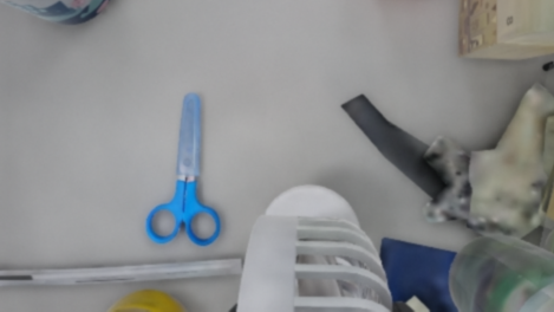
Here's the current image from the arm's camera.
Q1. left/right distance from the fingertips to the white paper wrapped straw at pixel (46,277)
[A] 21.9 cm to the right
[B] 21.9 cm to the left
A1. [B] 21.9 cm to the left

Q2. left/right distance from the fingertips to the blue scissors at pixel (178,205)
[A] 11.2 cm to the right
[B] 11.2 cm to the left
A2. [B] 11.2 cm to the left

Q3. left/right distance from the fingertips to the dark grey strip
[A] 7.0 cm to the right
[B] 7.0 cm to the left
A3. [A] 7.0 cm to the right

Q4. left/right distance from the fingertips to the mottled grey scrap
[A] 11.0 cm to the right
[B] 11.0 cm to the left
A4. [A] 11.0 cm to the right

Q5. Checking: how far is the dark grey strip from my camera right now?
[A] 32.1 cm
[B] 21.3 cm
[C] 48.4 cm
[D] 14.1 cm
A5. [A] 32.1 cm

Q6. if the hand moves 30 cm straight ahead, does it still fall short of the mottled grey scrap
[A] No
[B] Yes
A6. [A] No

